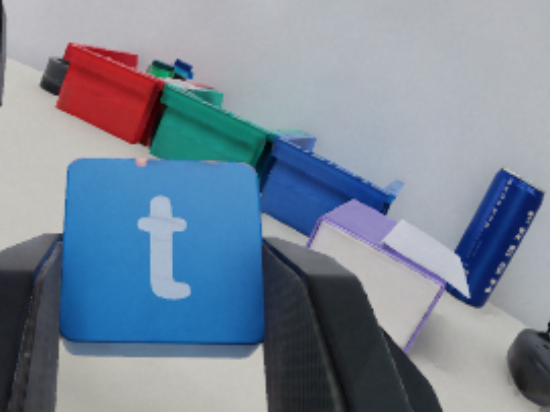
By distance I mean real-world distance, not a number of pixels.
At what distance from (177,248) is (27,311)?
3.6 centimetres

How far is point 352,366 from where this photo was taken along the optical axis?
0.215 feet

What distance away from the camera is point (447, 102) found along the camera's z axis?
72.2 centimetres

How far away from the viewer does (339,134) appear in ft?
2.489

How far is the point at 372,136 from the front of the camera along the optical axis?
2.458 ft

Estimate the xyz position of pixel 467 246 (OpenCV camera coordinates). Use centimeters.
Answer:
(20.2, 3.7, 65.7)

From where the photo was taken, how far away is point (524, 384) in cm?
47.2

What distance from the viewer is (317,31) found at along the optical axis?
2.457 feet

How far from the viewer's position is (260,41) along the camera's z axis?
76.8 centimetres

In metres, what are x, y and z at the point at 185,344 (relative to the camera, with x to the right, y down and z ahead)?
(-0.013, 0.021, 0.094)

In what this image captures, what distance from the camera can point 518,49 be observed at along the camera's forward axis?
2.271 feet

